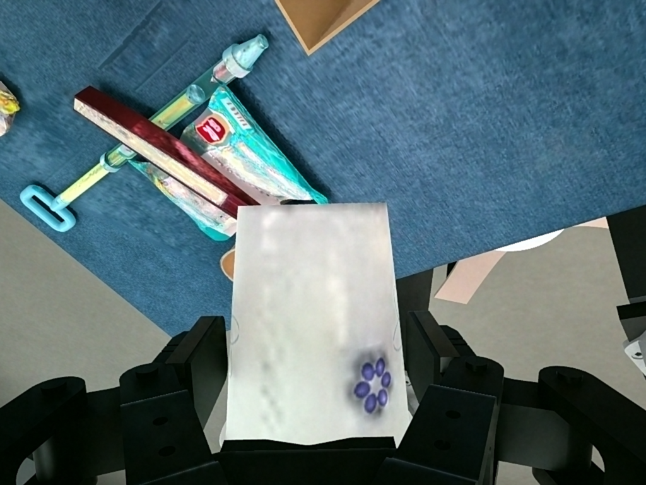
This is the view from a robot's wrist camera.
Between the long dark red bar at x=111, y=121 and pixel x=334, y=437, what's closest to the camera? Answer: Pixel x=334, y=437
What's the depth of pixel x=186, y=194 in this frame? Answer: 60.3cm
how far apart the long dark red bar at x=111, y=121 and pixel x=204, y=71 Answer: 12.3cm
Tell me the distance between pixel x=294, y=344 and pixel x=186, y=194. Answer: 50.9cm
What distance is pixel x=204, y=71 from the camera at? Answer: 50.7cm
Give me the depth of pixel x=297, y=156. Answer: 55.1cm
